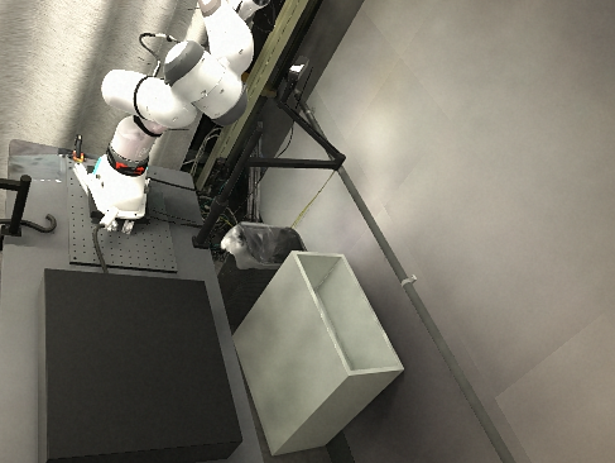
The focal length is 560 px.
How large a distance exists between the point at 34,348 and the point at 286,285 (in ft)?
4.18

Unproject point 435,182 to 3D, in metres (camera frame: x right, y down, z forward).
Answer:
(0.514, -0.196, 2.239)

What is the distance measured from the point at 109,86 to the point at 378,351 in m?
1.50

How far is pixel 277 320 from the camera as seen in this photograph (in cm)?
249.5

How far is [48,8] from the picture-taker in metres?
1.83

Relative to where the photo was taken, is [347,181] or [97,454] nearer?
[97,454]

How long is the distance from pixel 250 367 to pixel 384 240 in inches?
35.02

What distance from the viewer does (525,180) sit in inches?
74.56

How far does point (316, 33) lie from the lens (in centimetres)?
309.6

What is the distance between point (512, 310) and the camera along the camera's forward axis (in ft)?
6.18

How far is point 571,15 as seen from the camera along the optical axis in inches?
71.60

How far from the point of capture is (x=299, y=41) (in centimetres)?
304.8

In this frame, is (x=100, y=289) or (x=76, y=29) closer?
(x=100, y=289)

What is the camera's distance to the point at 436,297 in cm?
216.9

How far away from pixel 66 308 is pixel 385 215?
4.882 feet

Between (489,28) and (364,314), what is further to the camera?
(364,314)

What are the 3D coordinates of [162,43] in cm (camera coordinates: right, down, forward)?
(-54.8, -70.7, 210.4)
